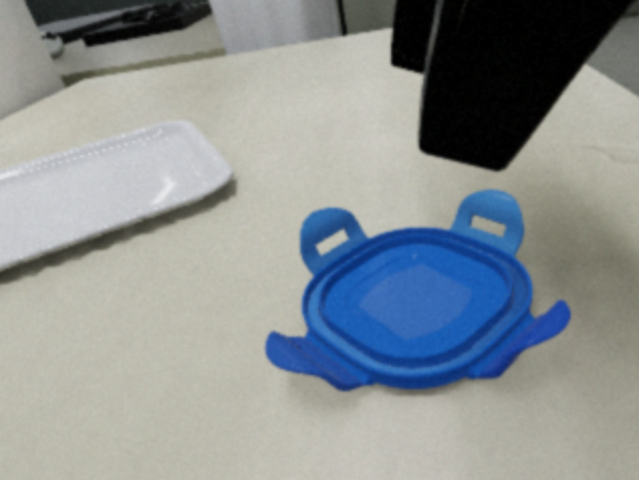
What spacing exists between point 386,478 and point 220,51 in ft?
2.84

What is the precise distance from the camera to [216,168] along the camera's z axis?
0.33 metres

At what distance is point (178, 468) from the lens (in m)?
0.14

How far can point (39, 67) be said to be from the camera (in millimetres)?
744

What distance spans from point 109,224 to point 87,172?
14.3cm

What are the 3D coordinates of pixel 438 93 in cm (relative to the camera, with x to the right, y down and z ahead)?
(2.5, -3.0, 9.6)

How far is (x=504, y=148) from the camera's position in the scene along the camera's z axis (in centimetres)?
10.1

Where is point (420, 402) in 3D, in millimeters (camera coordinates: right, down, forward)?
(33, 51, 145)

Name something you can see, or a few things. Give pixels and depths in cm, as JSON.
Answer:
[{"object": "blue lid", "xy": [392, 323], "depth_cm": 17.2}]

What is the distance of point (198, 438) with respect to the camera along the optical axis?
0.15 metres

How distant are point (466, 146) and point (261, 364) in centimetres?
11.2

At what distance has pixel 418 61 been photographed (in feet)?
0.64

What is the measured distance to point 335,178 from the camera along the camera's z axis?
0.980 feet

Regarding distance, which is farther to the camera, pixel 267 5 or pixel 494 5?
pixel 267 5

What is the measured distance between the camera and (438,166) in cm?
28.4

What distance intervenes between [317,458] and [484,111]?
105 millimetres
